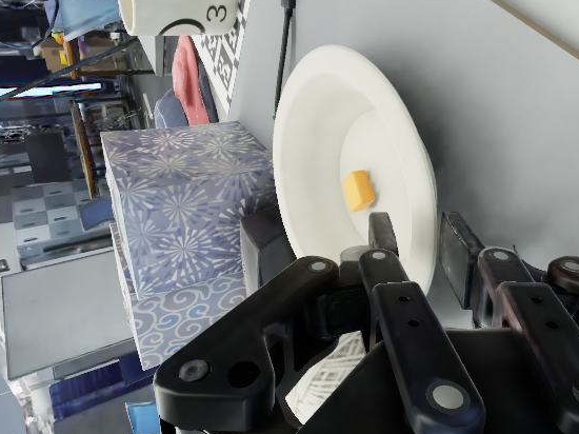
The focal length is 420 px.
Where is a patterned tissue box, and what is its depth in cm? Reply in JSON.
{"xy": [176, 172], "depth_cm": 33.6}
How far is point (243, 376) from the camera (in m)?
0.079
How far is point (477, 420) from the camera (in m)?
0.067
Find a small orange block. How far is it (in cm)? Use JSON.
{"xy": [359, 186], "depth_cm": 25.5}
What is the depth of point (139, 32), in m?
0.383
